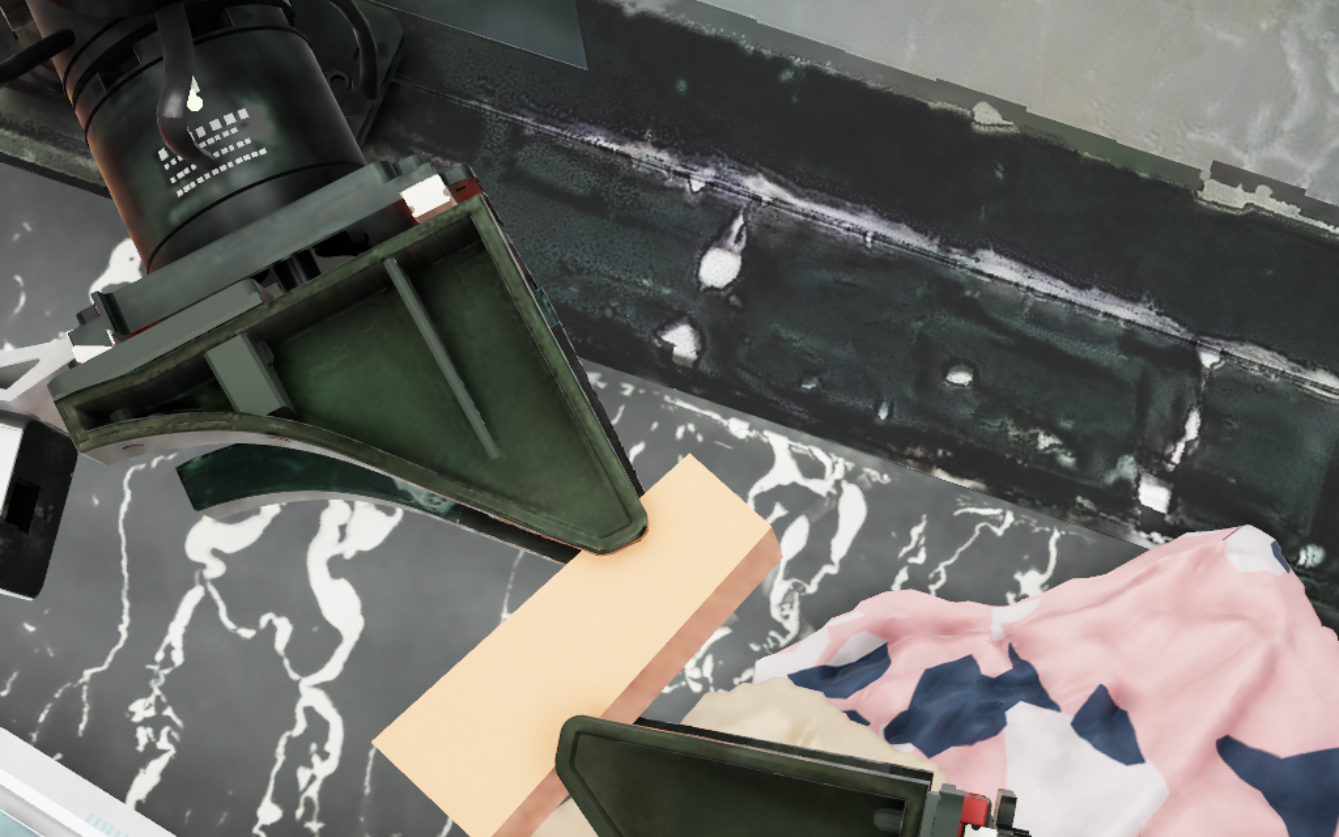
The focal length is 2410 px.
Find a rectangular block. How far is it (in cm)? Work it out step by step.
Location: (552, 645)
Edge pixels: (436, 804), (740, 499)
Size in the image = sqrt((740 - 436)^2 + (804 - 499)^2) = 431 px
Real size ≈ 9.2 cm
Depth = focal length * real size / size in the image = 2410 * 9.2 / 431 = 51.4 cm
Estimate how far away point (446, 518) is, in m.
0.587
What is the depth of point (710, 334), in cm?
82.4
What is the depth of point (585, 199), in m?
0.840
